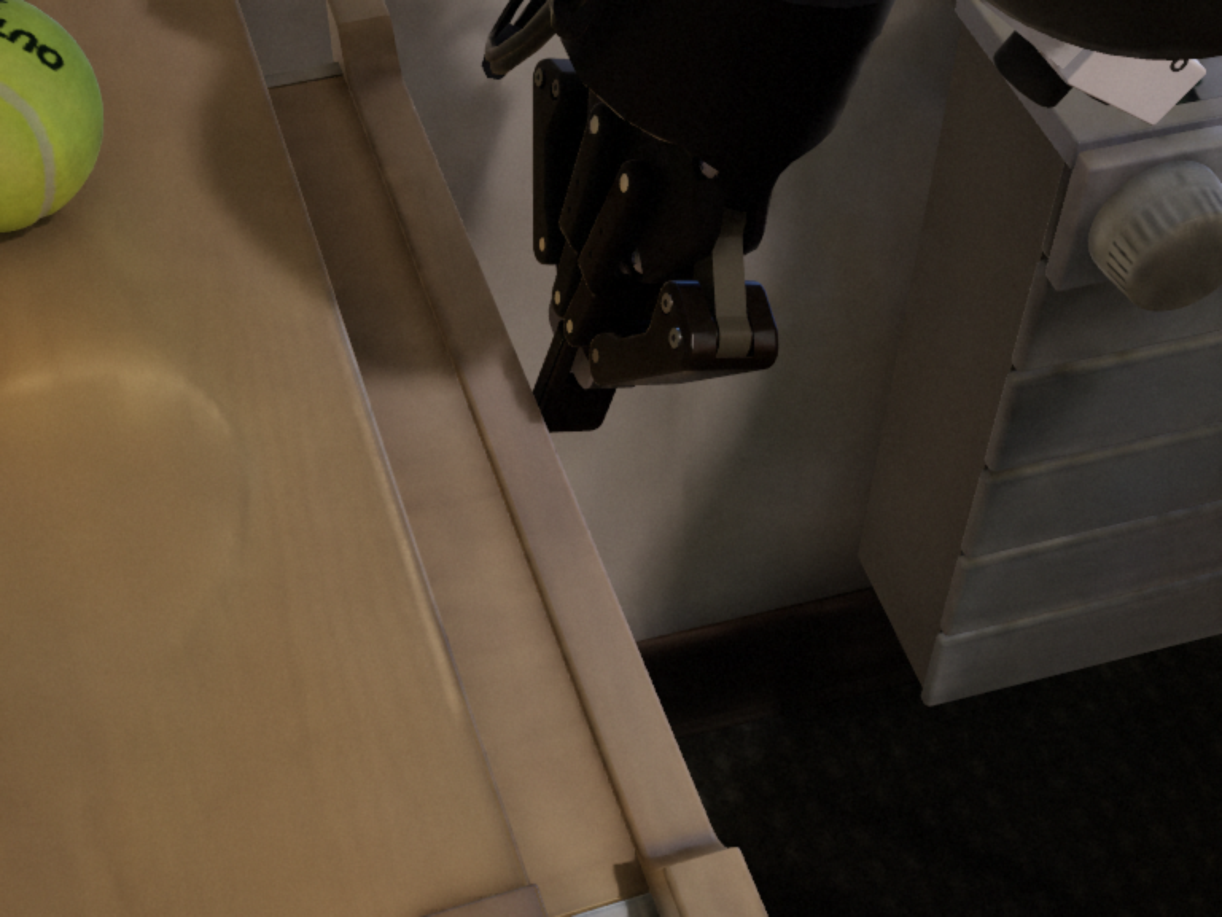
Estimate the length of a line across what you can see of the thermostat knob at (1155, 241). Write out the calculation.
Physical span ≈ 6.4 cm
Opposite edges: (1155, 165), (1155, 311)
Span in pixels = 311 - 165 = 146 px
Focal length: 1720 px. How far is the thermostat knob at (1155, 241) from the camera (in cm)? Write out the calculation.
Distance = focal length × physical span / span in pixels = 1720 × 6.4 / 146 = 75.4 cm
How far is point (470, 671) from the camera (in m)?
0.45
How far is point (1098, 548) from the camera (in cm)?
98.0
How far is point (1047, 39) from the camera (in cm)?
40.8
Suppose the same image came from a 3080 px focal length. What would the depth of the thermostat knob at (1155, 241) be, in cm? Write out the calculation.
Distance = focal length × physical span / span in pixels = 3080 × 6.4 / 146 = 135.0 cm
